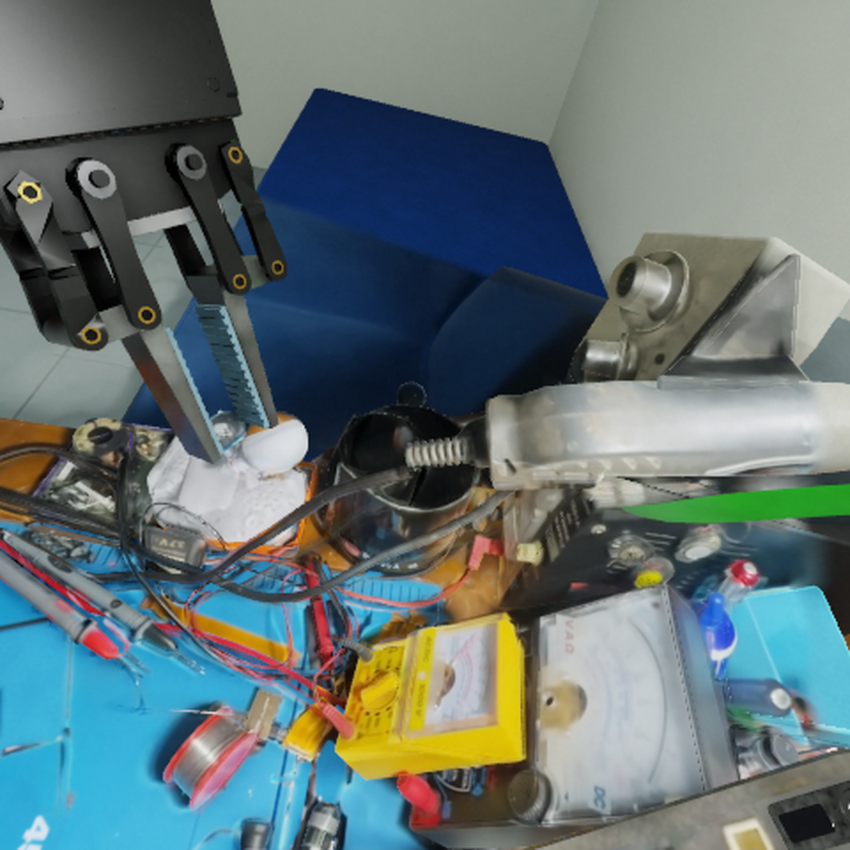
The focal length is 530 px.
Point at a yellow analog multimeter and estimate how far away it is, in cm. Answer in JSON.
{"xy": [420, 719], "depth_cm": 23.8}
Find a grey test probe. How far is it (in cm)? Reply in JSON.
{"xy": [137, 620], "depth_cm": 29.6}
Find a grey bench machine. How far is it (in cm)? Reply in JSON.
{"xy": [785, 392], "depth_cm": 16.6}
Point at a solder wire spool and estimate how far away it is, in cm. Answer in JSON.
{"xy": [204, 753], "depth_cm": 24.5}
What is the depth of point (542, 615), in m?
0.282
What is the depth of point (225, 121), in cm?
20.9
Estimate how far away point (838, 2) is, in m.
0.731
